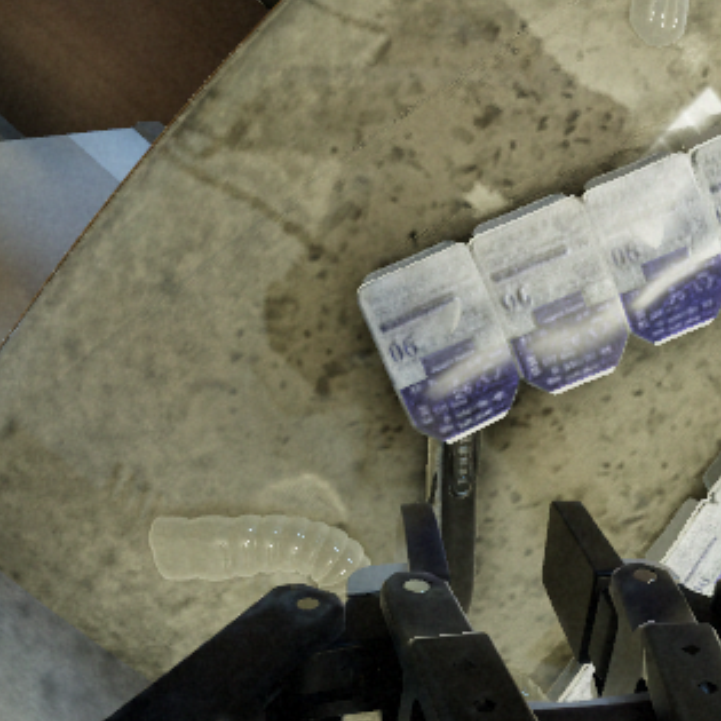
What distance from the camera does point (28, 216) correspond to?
455mm

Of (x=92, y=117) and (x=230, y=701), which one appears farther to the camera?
(x=92, y=117)

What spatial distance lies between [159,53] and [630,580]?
965mm

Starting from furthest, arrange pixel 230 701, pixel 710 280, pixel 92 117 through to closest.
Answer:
1. pixel 92 117
2. pixel 710 280
3. pixel 230 701

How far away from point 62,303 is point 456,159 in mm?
108

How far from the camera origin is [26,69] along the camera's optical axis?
0.91 m

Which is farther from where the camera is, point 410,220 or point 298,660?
point 410,220

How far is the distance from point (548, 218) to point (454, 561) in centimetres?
9.5

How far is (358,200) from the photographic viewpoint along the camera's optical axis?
0.581ft

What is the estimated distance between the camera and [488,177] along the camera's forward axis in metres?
0.17

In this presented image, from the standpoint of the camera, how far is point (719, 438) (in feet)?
0.65

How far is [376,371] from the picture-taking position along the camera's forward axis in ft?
0.63

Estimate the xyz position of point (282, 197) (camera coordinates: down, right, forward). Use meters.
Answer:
(-0.040, -0.019, 0.176)

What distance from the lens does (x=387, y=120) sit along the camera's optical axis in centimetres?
17.1

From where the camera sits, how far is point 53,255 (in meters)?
0.44

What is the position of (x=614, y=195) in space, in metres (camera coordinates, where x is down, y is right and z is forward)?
(-0.039, 0.060, 0.164)

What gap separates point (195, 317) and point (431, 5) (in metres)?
0.10
